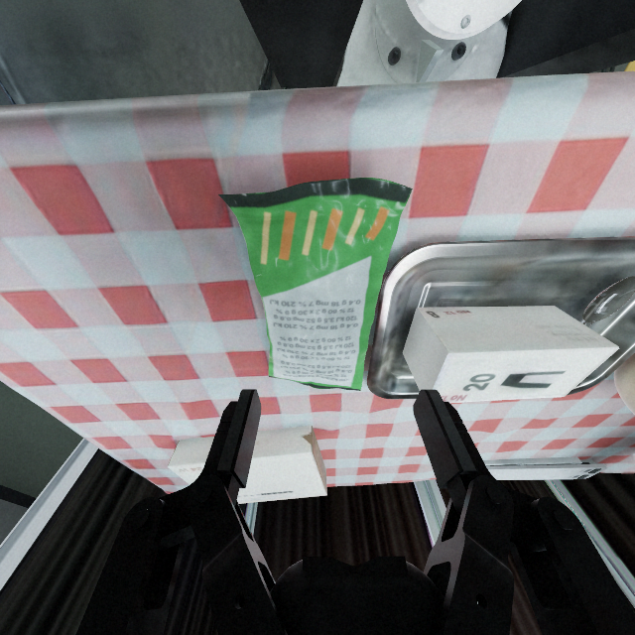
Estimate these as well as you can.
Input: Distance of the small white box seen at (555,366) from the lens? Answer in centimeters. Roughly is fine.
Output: About 16 cm
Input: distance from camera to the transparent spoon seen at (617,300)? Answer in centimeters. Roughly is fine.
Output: About 19 cm
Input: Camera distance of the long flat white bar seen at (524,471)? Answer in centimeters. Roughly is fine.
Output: About 41 cm
